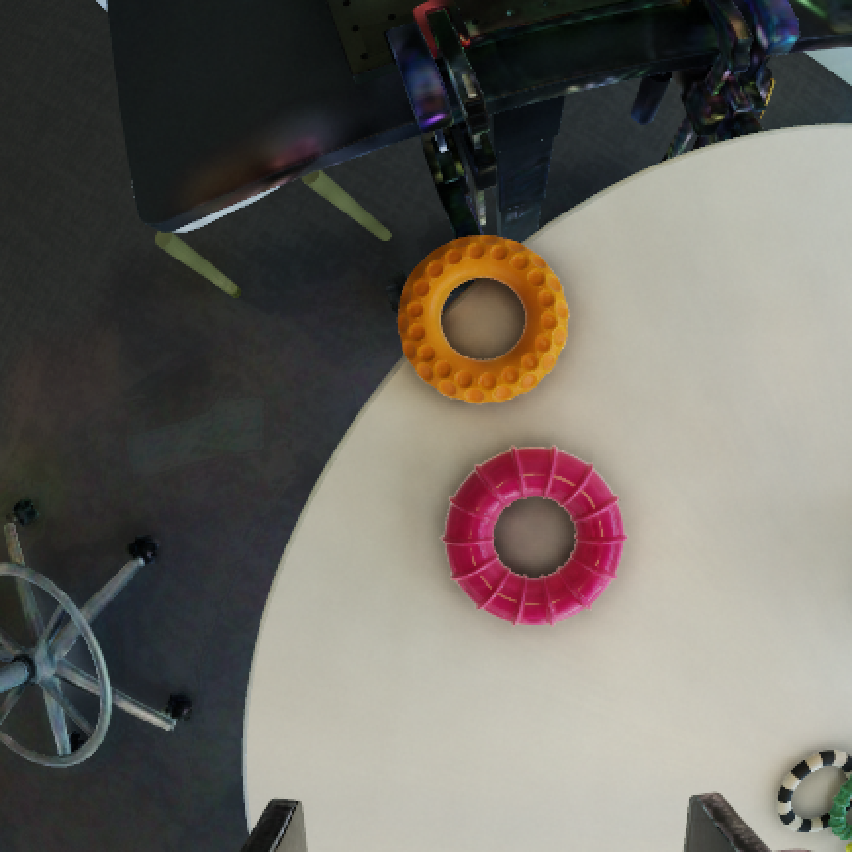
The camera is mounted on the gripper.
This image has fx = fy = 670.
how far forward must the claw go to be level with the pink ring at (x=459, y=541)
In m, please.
0.189 m

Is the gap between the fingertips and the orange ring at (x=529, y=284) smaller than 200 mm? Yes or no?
no

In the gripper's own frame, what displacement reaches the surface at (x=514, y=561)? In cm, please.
right by 2.3 cm; up by 3.6 cm; forward by 21.6 cm

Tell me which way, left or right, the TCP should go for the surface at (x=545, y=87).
right

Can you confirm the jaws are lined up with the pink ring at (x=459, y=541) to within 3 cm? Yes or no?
no

